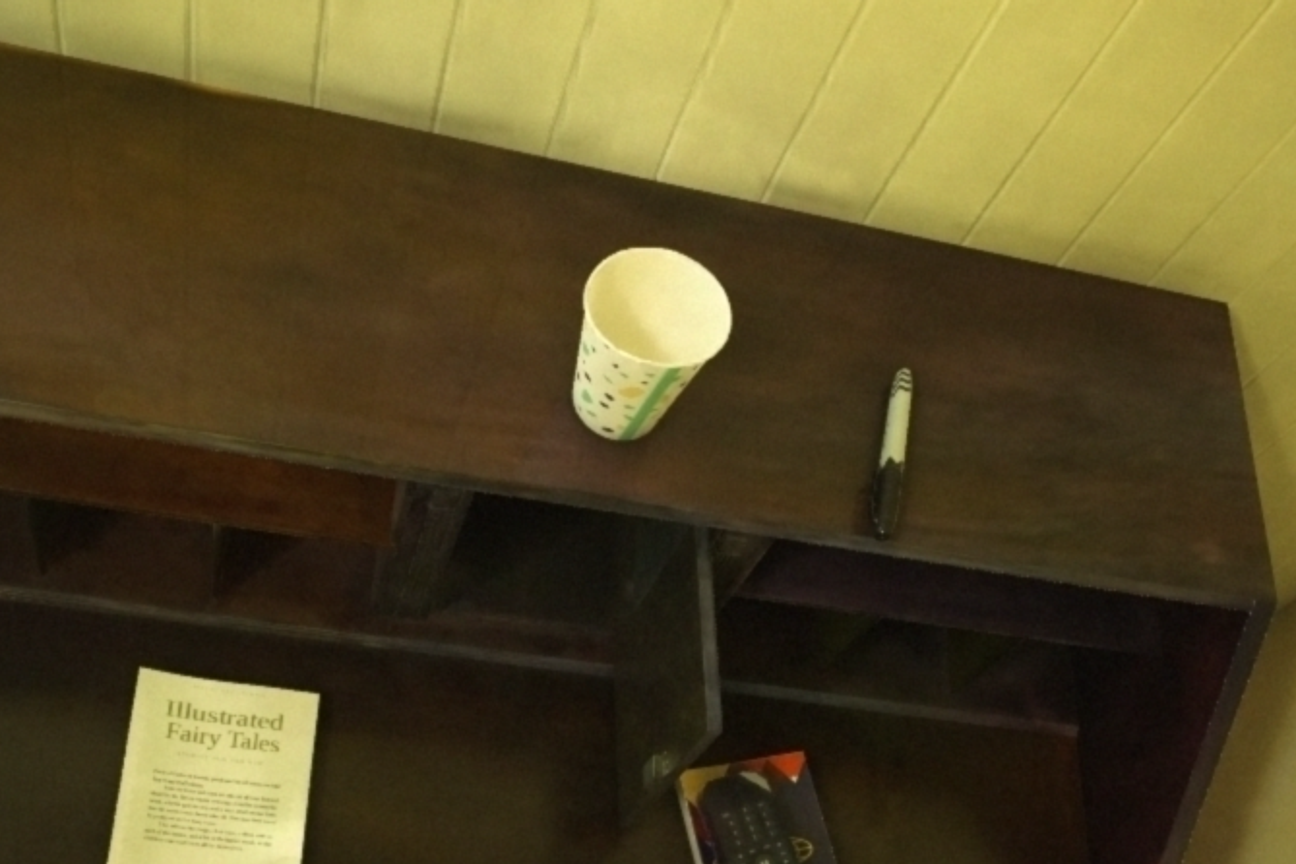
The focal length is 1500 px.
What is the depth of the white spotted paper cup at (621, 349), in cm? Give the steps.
Physical size ≈ 12.2 cm
Opposite edges: (574, 404), (697, 263)
Size in the image = √((697 − 574)² + (404 − 263)²) = 187 px
Distance = focal length × physical size / size in the image = 1500 × 12.2 / 187 = 97.9 cm
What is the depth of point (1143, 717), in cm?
120.1
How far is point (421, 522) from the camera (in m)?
1.01
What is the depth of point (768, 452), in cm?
101.1
